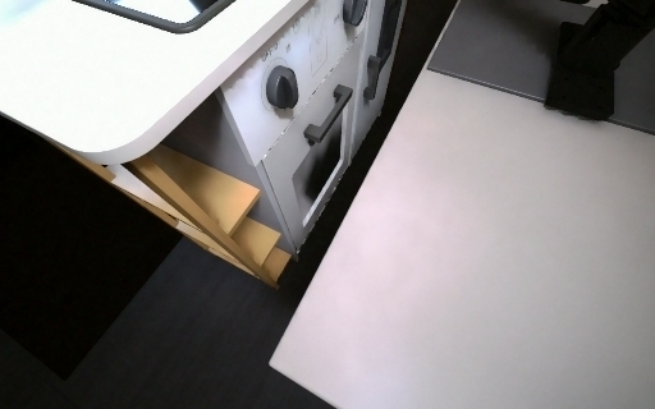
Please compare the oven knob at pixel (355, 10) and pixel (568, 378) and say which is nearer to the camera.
Pixel (568, 378).
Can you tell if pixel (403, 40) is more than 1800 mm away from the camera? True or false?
False.
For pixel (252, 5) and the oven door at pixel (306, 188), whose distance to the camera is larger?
The oven door at pixel (306, 188).
